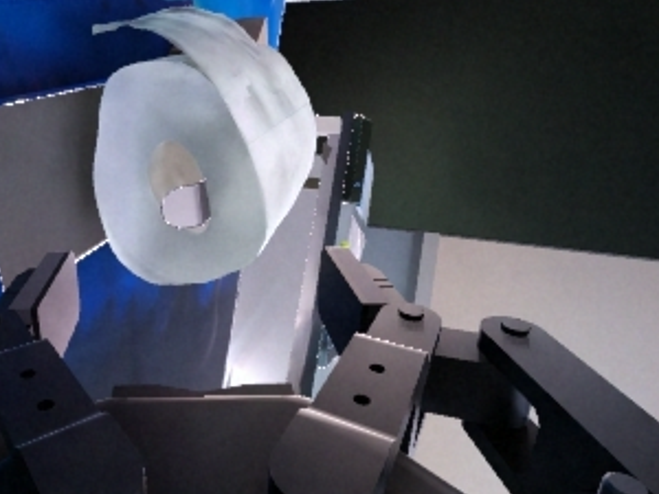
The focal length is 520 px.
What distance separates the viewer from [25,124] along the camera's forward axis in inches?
8.32

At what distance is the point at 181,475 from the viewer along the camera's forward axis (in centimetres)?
6.8

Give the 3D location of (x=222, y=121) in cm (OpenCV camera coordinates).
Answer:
(-4.8, -5.5, 22.0)

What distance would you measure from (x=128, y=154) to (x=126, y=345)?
161mm

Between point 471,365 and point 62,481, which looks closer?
point 62,481

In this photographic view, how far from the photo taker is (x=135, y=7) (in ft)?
0.961

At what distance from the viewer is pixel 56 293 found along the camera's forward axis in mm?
117

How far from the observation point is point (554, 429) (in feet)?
0.315

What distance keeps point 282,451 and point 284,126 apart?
0.224m

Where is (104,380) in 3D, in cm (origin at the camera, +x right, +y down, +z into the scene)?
(-14.9, 8.8, 31.6)

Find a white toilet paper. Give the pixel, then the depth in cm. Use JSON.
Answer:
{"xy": [209, 91], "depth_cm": 21.5}

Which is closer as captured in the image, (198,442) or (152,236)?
(198,442)

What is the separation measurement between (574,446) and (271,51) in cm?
26.2

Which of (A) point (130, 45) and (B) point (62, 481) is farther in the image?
(A) point (130, 45)

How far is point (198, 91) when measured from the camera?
21.6 centimetres

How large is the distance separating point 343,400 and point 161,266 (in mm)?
200

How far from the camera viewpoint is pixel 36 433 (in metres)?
0.062

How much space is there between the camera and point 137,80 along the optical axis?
0.219m
